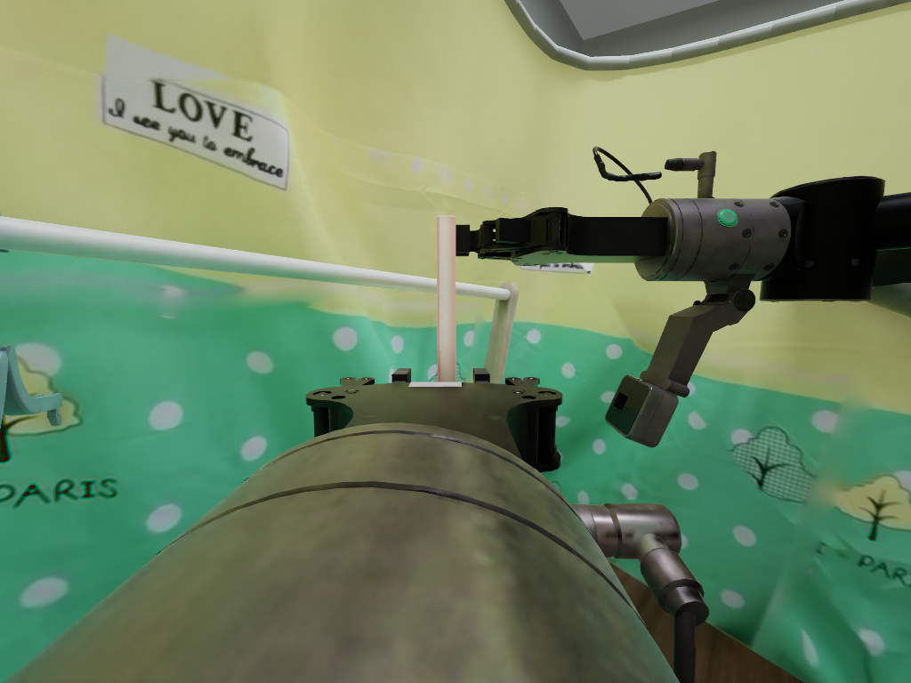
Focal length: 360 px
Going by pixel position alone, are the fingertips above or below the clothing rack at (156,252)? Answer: Below
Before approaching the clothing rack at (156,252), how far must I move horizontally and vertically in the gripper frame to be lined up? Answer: Left: 16.0 cm / up: 7.2 cm
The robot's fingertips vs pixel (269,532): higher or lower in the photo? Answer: Higher
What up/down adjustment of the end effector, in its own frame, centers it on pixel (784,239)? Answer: Up: 8.5 cm
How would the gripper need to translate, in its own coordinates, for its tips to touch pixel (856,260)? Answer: Right: 26.5 cm / up: 7.2 cm / forward: 4.4 cm
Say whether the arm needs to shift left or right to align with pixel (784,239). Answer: Right
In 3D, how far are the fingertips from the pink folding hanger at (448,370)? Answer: 1.1 cm
